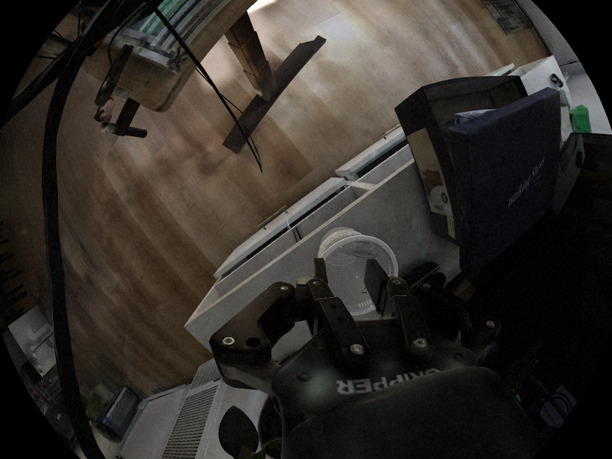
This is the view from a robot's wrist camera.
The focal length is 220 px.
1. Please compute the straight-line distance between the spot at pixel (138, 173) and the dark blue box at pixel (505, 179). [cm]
141.3 centimetres.
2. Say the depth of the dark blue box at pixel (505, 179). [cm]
22.6 centimetres.
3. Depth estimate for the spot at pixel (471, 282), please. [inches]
14.2 inches.
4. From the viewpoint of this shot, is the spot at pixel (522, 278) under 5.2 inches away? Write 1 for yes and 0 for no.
0
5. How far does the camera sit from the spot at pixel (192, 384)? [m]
0.955 metres.
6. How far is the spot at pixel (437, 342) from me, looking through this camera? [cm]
7.4 centimetres.
